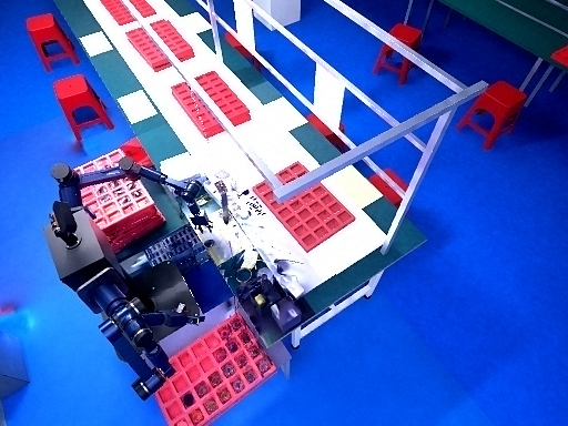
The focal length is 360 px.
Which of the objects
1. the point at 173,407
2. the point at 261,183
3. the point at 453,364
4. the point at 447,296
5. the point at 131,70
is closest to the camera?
the point at 173,407

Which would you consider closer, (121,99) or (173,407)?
(173,407)

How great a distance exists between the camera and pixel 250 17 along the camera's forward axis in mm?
2070

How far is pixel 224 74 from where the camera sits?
2824 millimetres

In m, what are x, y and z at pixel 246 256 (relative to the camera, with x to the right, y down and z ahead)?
(-0.208, 0.245, 2.038)

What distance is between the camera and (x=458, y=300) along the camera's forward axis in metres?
2.651

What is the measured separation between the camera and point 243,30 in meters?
2.223

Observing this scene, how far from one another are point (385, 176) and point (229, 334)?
3.643 ft

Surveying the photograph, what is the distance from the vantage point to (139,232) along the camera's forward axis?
2.224m

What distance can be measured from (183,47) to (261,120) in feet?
3.321

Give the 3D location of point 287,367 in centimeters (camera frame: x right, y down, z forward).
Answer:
(2.2, 87.6, 206.1)

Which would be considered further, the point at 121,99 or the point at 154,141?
the point at 121,99

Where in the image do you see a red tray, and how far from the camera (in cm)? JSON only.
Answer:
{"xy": [199, 363], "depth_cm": 179.2}

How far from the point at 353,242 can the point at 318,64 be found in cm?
92.8

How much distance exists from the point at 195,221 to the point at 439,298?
1.852m

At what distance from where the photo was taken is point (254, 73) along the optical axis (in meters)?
2.957

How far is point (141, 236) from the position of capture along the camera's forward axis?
2277 mm

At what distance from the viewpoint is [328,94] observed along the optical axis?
5.783 feet
